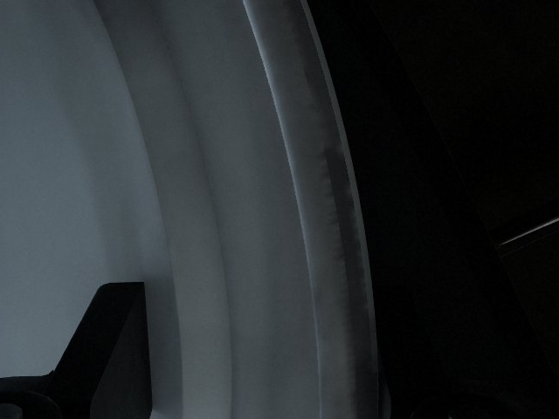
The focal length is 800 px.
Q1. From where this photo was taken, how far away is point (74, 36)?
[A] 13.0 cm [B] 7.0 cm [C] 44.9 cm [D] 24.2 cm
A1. A

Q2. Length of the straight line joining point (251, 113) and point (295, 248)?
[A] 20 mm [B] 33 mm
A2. A

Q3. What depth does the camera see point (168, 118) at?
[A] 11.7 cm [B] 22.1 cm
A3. A

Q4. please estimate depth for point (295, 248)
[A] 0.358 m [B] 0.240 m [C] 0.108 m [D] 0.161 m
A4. C

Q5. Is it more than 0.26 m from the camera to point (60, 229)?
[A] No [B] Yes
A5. A

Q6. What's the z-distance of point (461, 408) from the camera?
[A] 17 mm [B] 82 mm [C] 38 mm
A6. B

